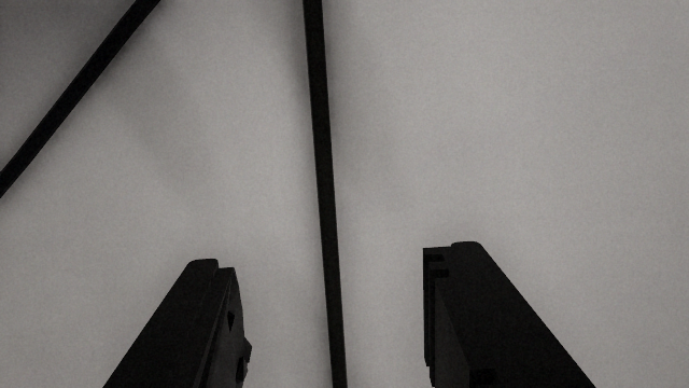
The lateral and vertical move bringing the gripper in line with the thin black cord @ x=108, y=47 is 0.035 m left and 0.031 m up.
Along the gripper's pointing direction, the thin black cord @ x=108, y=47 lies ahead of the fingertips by 0.026 m.
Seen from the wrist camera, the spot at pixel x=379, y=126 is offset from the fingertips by 0.007 m right.
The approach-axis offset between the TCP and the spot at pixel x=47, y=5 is 0.029 m.
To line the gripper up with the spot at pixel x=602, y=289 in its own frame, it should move 0.051 m right and 0.014 m down.
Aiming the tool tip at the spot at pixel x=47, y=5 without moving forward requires 0.045 m left and 0.037 m up.
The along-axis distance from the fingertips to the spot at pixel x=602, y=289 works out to 0.029 m.
